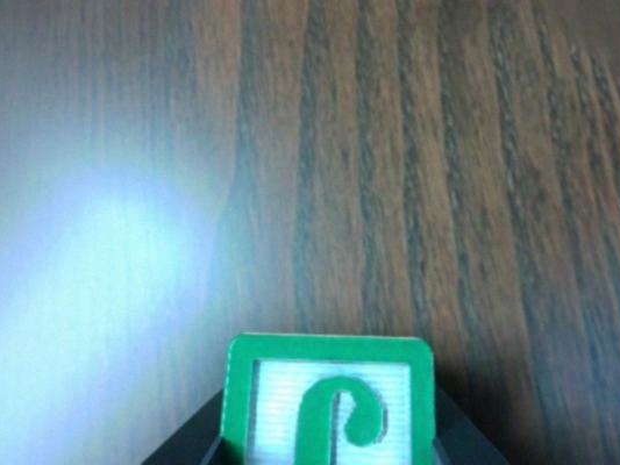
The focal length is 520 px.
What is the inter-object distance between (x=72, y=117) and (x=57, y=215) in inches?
0.99

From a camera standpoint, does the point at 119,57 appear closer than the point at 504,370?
No

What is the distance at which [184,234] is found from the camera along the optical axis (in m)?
0.116

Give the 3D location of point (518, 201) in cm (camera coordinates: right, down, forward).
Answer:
(4.5, -0.7, 10.9)

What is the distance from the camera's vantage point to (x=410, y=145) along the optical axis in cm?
11.6

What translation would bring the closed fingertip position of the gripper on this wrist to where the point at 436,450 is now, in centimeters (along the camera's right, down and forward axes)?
(1.3, -0.4, -2.9)

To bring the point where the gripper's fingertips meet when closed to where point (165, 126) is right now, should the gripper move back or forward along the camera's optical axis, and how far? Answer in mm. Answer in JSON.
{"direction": "forward", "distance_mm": 28}

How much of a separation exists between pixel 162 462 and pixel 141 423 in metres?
0.044

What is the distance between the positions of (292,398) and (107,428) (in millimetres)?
52

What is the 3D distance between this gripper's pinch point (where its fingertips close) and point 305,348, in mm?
27

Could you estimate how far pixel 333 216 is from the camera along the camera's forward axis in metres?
0.113

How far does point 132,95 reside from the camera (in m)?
0.128

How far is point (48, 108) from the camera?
13.0cm

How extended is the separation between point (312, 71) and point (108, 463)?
3.78 inches

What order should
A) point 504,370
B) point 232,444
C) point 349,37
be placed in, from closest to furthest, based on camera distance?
point 232,444
point 504,370
point 349,37

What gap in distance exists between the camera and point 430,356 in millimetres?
74

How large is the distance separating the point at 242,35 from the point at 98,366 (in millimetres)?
84

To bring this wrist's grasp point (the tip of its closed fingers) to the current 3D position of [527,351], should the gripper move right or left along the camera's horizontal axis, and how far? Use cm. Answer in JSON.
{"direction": "right", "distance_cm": 3.9}

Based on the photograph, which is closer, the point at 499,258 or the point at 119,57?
the point at 499,258

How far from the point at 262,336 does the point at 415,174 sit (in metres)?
0.056

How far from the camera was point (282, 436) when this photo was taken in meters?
0.073

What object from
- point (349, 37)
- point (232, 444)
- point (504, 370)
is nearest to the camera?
point (232, 444)

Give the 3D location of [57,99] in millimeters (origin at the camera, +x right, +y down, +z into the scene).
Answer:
(-62, -33, 131)

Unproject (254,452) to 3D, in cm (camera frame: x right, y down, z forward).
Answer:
(-0.8, 3.1, 7.2)

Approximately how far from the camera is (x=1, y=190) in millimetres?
125

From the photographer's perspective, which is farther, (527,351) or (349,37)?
(349,37)

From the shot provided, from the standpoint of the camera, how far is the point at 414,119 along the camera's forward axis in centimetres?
11.8
